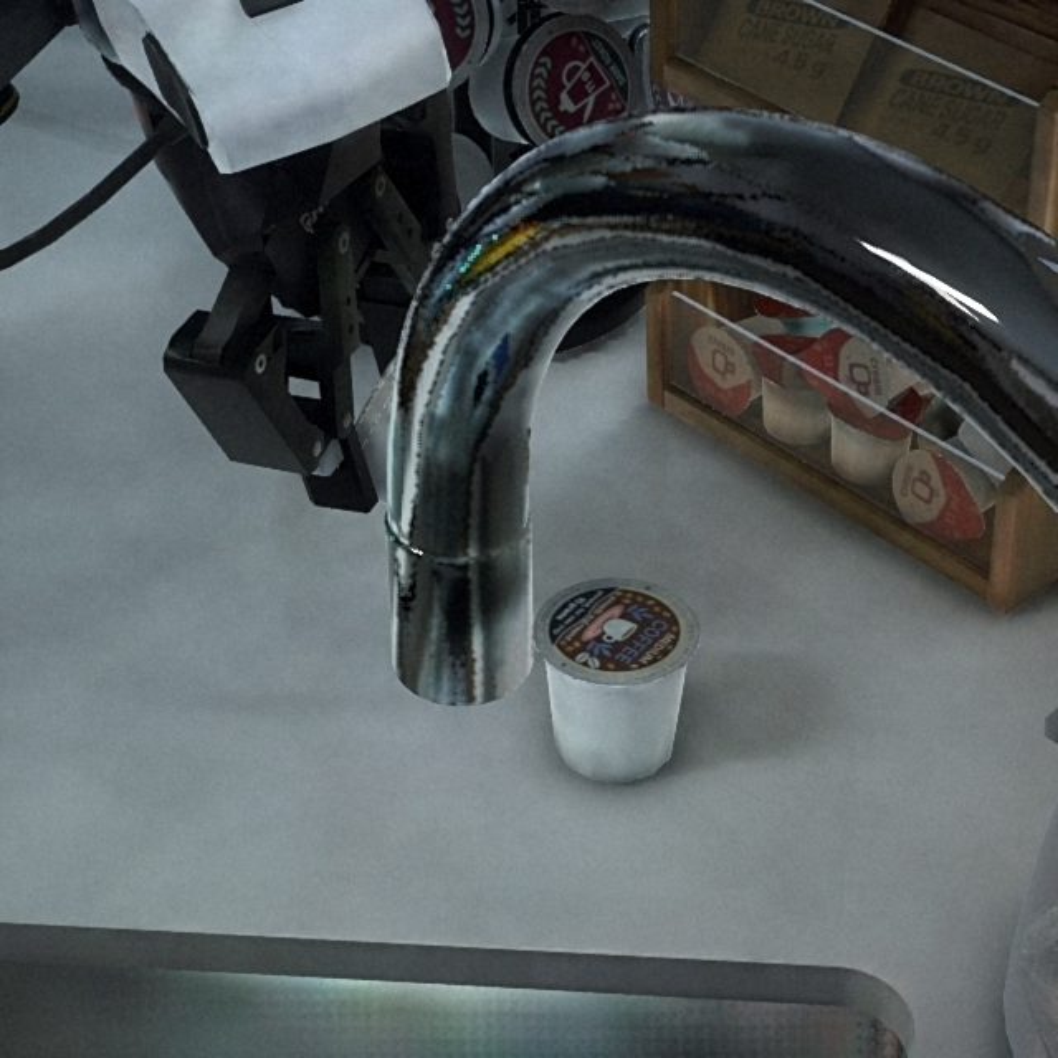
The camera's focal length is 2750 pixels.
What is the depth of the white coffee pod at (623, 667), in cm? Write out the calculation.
Physical size ≈ 6.1 cm
Edges: (605, 578), (646, 775)
Apparent size = √((646 − 605)² + (775 − 578)²) = 201 px
Distance from the camera = focal length × physical size / apparent size = 2750 × 6.1 / 201 = 83.5 cm
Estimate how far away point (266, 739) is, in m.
0.857
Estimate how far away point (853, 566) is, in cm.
92.3
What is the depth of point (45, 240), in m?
0.701
